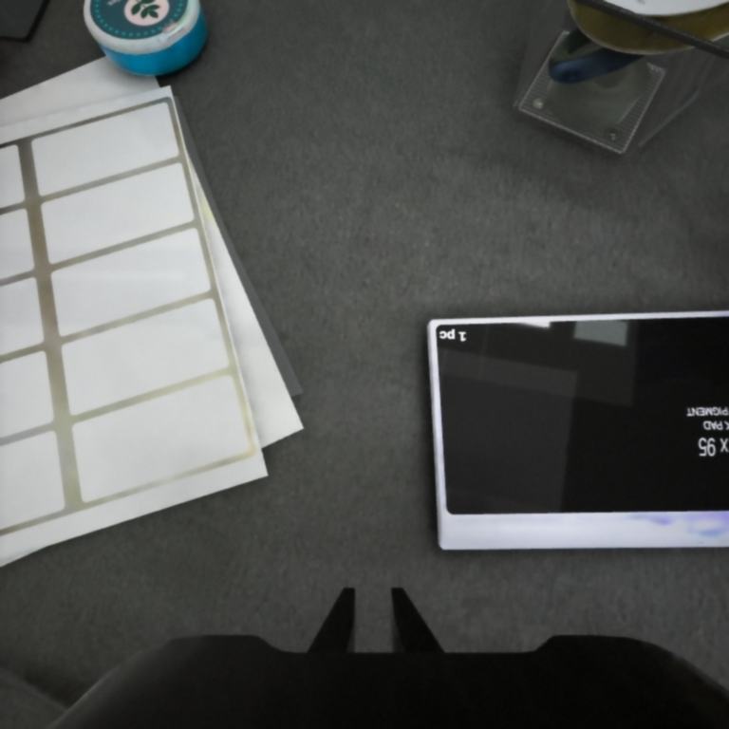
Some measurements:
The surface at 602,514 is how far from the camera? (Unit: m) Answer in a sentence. It's roughly 0.180 m from the lens.
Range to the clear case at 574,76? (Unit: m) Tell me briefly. About 0.201 m.
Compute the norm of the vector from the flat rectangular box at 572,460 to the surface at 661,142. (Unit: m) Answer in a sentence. That's roughly 0.222 m.
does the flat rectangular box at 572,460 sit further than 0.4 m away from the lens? Nope.
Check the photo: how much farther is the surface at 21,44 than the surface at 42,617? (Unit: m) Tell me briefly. 0.081 m behind.
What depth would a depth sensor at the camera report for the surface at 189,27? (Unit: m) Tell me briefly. Looks like 0.247 m.
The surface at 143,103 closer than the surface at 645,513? Nope.
